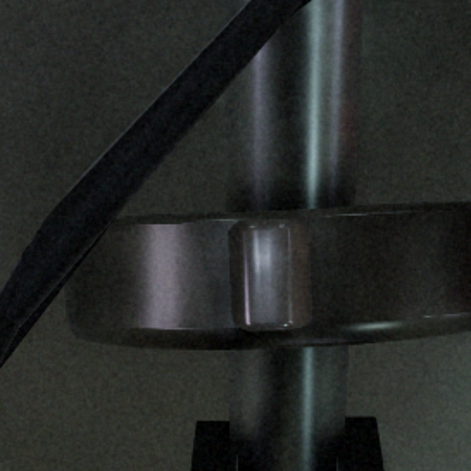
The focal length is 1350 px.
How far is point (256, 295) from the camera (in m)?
0.16
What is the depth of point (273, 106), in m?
0.16
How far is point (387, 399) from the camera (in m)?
0.31
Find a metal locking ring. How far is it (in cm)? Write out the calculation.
Position in the image: (166, 302)
Edges: (290, 210), (296, 348)
Size in pixels = √((296 - 290)² + (348 - 210)²) = 138 px
Actual size ≈ 1.7 cm
Depth = focal length × actual size / size in pixels = 1350 × 1.7 / 138 = 16.6 cm
